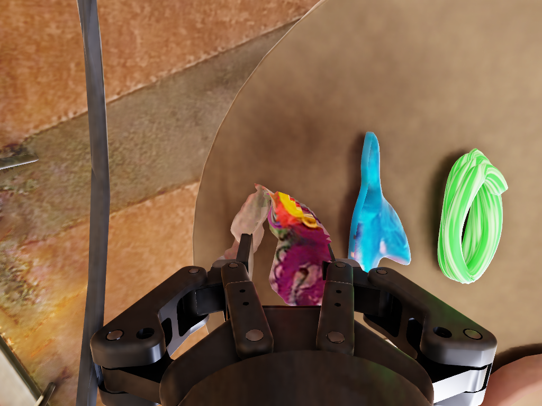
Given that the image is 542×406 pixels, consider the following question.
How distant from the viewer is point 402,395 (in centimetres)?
6.8

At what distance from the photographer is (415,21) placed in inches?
8.67

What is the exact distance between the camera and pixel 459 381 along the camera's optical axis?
10.9 centimetres

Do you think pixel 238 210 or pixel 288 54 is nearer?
pixel 288 54

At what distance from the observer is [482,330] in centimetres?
11.4

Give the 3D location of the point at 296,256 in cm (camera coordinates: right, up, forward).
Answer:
(1.3, -2.8, 17.2)

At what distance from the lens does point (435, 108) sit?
0.238 metres

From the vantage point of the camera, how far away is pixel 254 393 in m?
0.064

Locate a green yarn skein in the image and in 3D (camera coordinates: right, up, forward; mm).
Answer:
(467, 263), at (143, -44, 241)

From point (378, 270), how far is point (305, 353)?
92 mm

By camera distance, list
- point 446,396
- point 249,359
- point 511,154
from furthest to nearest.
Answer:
point 511,154 → point 446,396 → point 249,359

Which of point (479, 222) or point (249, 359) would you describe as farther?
point (479, 222)

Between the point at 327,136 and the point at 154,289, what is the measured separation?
16.4 cm

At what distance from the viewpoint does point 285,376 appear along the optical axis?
0.219 feet

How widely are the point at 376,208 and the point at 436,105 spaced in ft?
0.286

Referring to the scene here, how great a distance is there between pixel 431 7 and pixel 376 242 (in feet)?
0.533

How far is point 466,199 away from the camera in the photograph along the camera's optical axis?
0.216m

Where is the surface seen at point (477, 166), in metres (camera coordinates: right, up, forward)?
(0.133, 0.024, 0.213)
